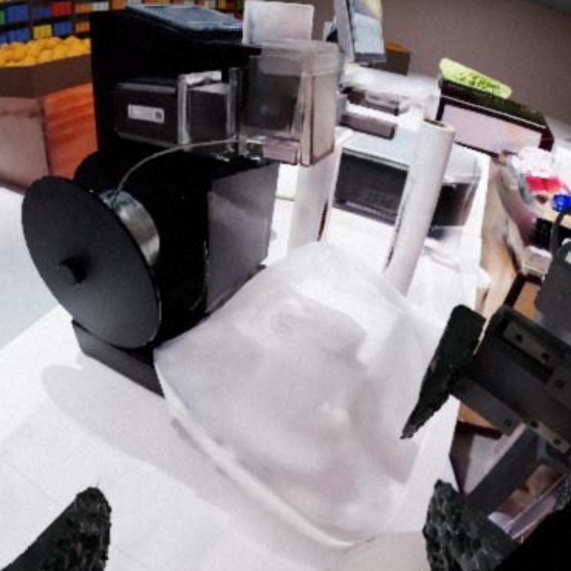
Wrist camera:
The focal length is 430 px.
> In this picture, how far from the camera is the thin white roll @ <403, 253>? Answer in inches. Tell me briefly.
Roughly 25.7 in.
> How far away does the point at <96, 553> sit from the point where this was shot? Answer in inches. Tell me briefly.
Roughly 3.5 in from the viewpoint.
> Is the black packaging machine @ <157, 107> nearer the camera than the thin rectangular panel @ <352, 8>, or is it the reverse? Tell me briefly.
the black packaging machine
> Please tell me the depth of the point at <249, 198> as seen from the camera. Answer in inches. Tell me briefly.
19.5 in from the camera.
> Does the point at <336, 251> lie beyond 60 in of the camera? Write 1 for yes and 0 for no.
0
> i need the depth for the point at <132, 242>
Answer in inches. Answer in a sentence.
Its depth is about 14.0 in.
